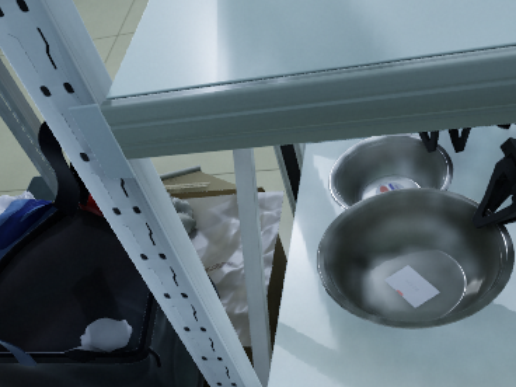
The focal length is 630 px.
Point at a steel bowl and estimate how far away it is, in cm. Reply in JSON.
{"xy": [376, 258], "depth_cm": 81.5}
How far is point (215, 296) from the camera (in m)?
0.636
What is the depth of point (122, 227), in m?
0.532
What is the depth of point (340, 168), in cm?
94.1
